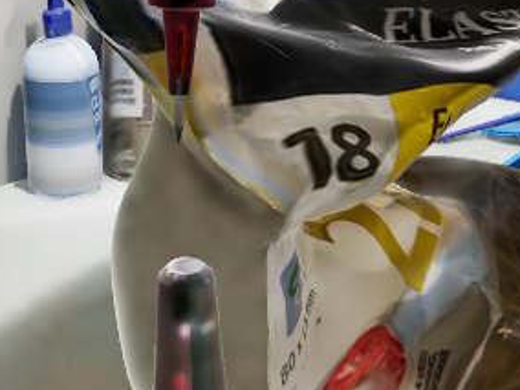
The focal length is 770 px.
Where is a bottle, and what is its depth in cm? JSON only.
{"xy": [77, 154], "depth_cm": 48.8}
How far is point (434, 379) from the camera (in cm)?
21.5
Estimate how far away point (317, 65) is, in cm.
21.2
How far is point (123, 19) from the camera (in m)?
0.205
